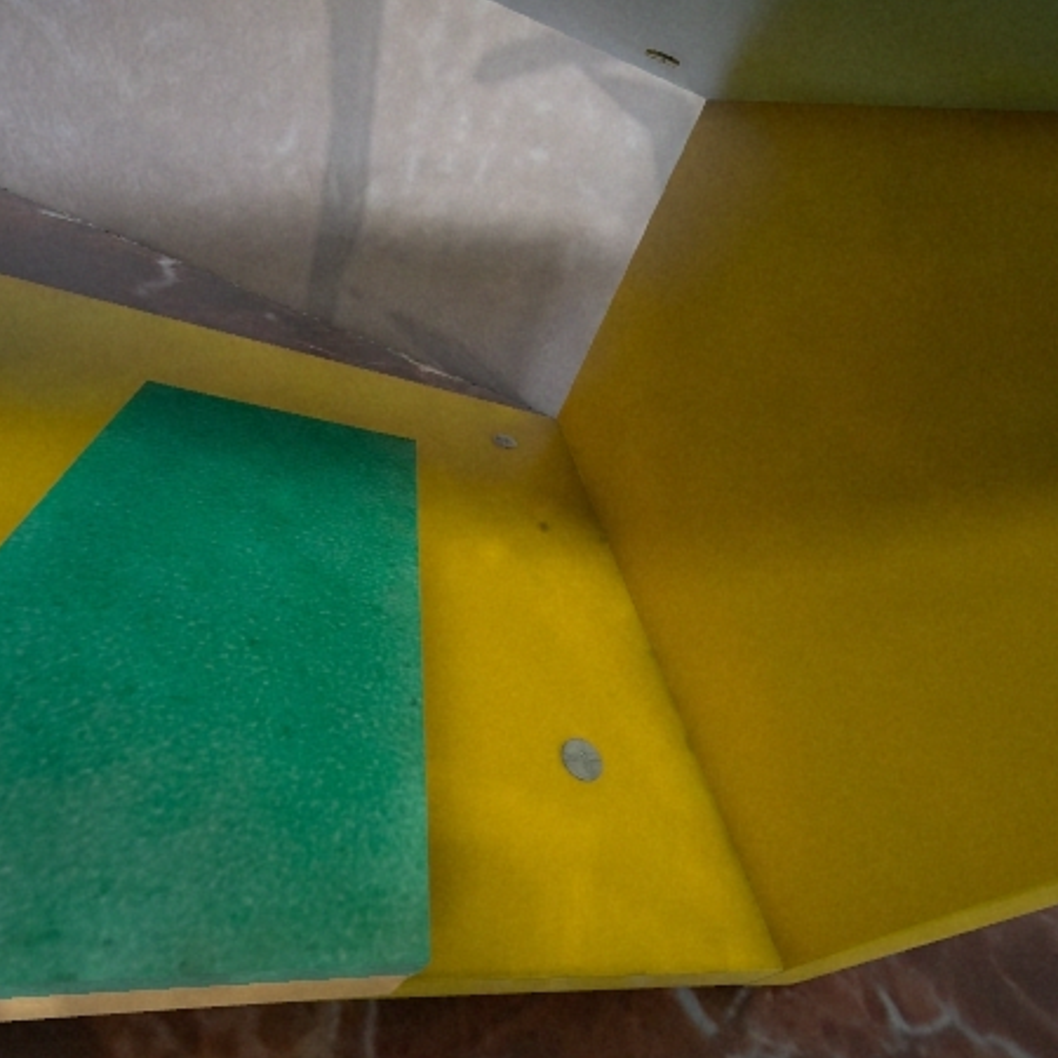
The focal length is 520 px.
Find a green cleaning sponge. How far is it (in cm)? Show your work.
Location: (205, 675)
Endpoints: (58, 477), (74, 1015)
Size in pixels = sqrt((74 - 58)^2 + (1015 - 477)^2) = 538 px
Real size ≈ 7.9 cm
Depth = focal length * real size / size in pixels = 520 * 7.9 / 538 = 7.6 cm
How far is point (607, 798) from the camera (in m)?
0.10
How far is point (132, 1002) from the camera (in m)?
0.06
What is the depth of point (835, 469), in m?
0.10
